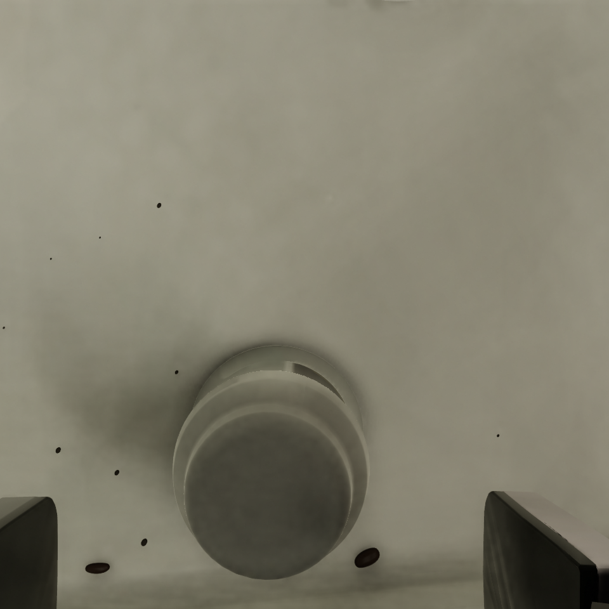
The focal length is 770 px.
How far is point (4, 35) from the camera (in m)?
0.199
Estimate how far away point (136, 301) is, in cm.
19.8
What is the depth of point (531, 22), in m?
0.198
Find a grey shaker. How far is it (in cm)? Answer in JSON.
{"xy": [250, 507], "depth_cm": 12.6}
